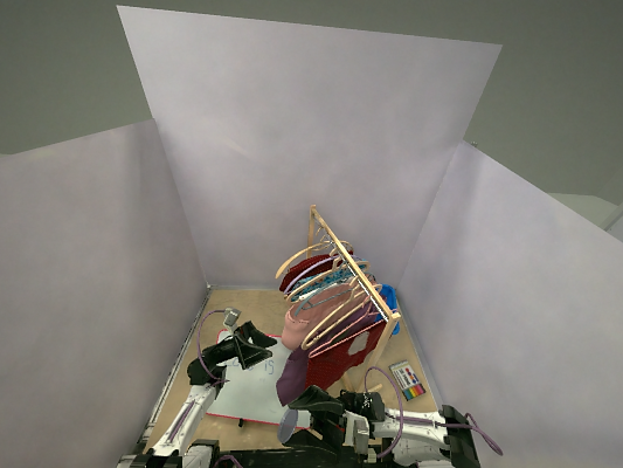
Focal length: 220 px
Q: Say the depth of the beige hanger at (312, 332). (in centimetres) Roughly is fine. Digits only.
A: 68
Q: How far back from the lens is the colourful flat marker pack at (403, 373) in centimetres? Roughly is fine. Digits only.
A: 99
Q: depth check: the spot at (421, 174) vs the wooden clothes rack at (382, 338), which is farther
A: spot at (421, 174)
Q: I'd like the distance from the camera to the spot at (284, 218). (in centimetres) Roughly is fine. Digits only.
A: 110
